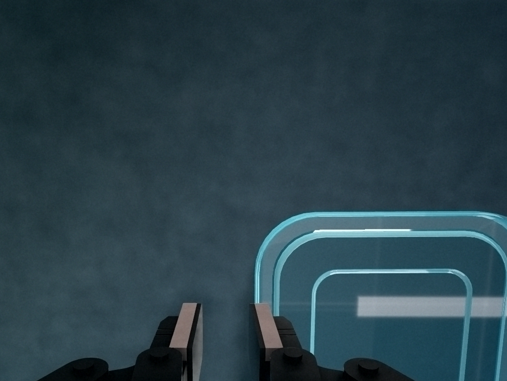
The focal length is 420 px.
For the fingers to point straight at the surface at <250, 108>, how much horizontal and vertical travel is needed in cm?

right 1.0 cm, up 8.1 cm

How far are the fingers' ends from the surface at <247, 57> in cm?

10.9 cm

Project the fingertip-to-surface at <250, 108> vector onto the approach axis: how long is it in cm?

4.1 cm

